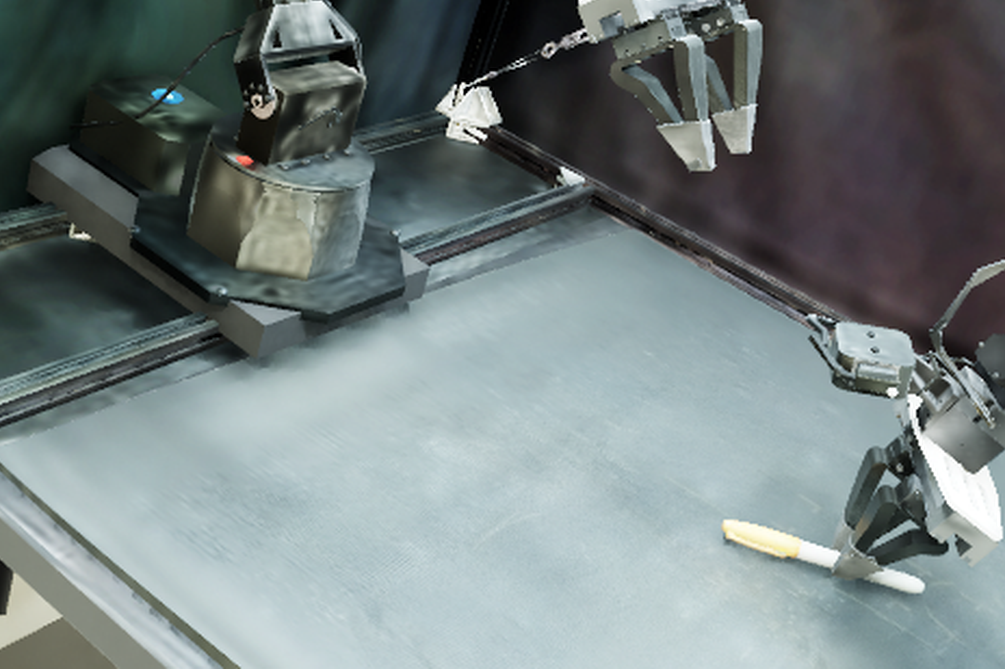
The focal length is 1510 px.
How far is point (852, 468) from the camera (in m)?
1.14
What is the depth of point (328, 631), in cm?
83.4
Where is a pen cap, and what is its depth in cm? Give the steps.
Location: (774, 542)
Endpoints: (721, 527), (797, 549)
Apparent size = √((797 − 721)² + (549 − 527)²) = 79 px
Real size ≈ 5.2 cm
Distance from the camera = focal length × real size / apparent size = 1510 × 5.2 / 79 = 99.4 cm
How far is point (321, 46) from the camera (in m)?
1.10
